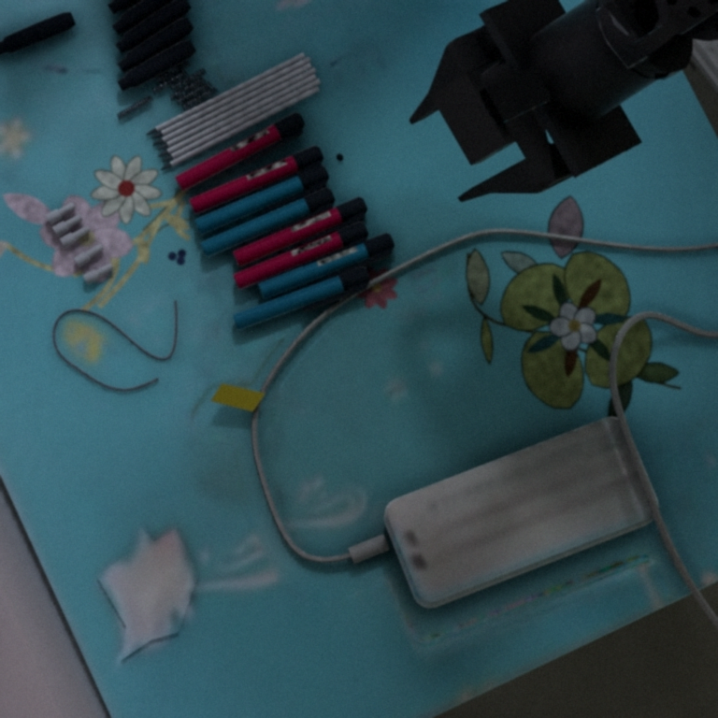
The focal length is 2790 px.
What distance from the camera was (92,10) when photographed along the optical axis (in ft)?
5.540

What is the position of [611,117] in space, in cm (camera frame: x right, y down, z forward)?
(13.9, -13.3, 152.9)

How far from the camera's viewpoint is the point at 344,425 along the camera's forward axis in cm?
164.6

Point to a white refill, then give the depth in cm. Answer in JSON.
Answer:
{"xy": [209, 102], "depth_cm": 167.5}

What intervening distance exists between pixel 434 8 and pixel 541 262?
169 millimetres

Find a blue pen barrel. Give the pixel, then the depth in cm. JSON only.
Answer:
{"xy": [278, 217], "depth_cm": 165.6}

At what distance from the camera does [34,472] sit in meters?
1.639

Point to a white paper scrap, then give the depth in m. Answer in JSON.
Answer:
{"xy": [142, 576], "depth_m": 1.627}

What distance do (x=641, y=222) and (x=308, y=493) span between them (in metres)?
0.257

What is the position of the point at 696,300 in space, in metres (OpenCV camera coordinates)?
(0.201, -0.035, 1.661)

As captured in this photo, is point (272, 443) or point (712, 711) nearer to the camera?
point (272, 443)

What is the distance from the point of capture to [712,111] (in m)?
2.197

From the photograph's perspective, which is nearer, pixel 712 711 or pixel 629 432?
pixel 629 432

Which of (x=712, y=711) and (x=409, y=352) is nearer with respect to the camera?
(x=409, y=352)

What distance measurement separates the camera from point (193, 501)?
163.7 centimetres

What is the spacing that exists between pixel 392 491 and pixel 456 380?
0.250 feet

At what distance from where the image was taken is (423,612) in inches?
64.04

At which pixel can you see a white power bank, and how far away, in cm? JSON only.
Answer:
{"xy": [516, 524], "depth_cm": 160.8}

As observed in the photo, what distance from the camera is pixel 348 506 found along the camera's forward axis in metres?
1.637

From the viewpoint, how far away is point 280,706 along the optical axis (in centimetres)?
161.6

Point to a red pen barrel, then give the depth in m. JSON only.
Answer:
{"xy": [294, 259], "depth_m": 1.652}

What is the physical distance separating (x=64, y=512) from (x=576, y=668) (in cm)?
78.9
